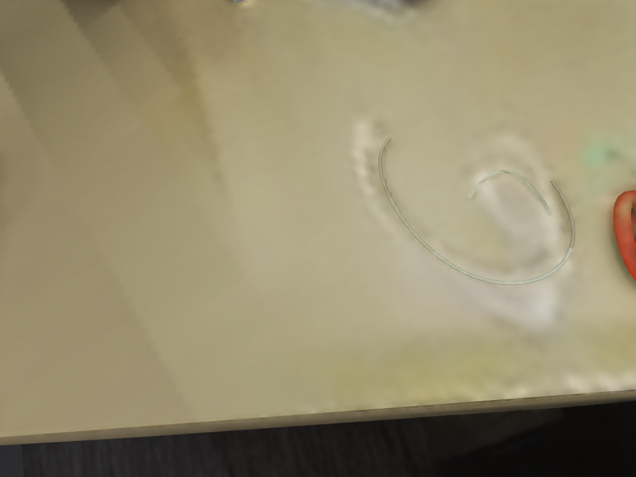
Query: how much further is the point at (35,474) than the point at (338,347) from the cam
Measure in millimetres. Leave out the unit.
Result: 797
Query: At what distance from the camera does the point at (633,306) appear? Measure in millimetres. Leave out the unit.
Result: 282
Query: How far away does the thin curved strand near (561,196) sit from the point where this was shot? Measure in millimetres. Leave out the unit.
Result: 302
Query: Camera distance of the point at (271,104)? Measure in millimetres. Leave out the unit.
Result: 361
Query: the depth at the point at (512,83)? Measure in millimetres. Leave out the unit.
Result: 329
Query: depth check: the point at (263,147) beyond the point at (255,451)? (yes/no)
Result: no
Query: Calculate the distance from the thin curved strand near (561,196) to the point at (512,83). Measure in millimetres. Leave out the unit.
Result: 72
